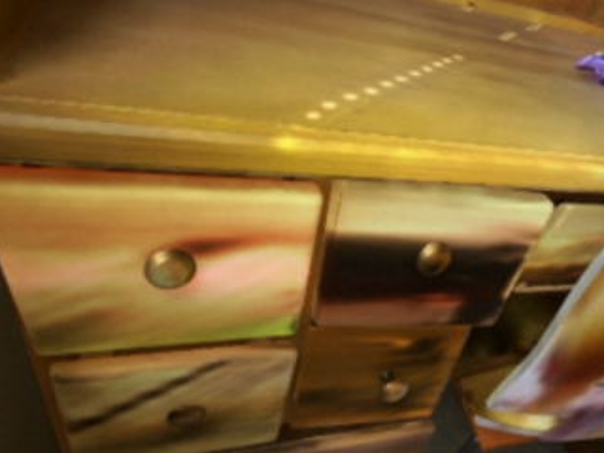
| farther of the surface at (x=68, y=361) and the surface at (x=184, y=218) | the surface at (x=68, y=361) |
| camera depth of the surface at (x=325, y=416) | 49.1 centimetres |
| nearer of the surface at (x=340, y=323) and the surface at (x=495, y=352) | the surface at (x=340, y=323) |
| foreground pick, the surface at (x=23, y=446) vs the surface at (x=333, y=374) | the surface at (x=333, y=374) |
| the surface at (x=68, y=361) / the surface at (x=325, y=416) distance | 23.7 centimetres |
